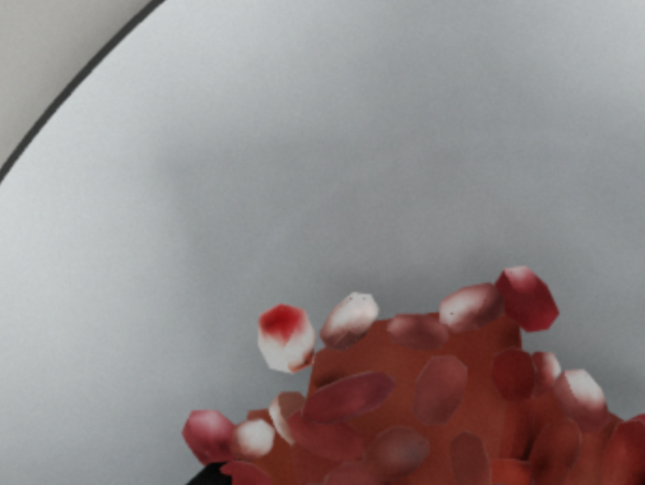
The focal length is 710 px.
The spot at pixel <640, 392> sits 137 millimetres from the camera.
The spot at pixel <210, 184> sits 124 millimetres from the camera.
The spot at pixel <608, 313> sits 130 millimetres from the camera.
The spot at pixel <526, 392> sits 83 millimetres from the camera.
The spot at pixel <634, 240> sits 122 millimetres from the camera.
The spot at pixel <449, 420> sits 90 millimetres from the camera.
